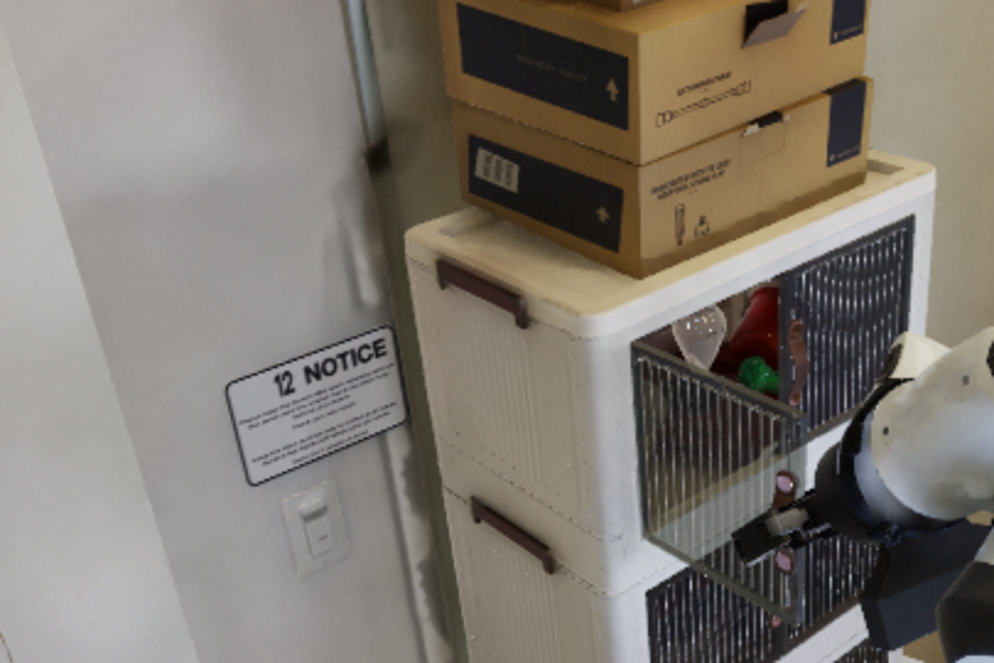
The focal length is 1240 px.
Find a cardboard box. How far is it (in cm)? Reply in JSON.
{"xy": [565, 82], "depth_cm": 105.9}
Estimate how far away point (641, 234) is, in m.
1.070
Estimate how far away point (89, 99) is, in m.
1.111
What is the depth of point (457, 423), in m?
1.254
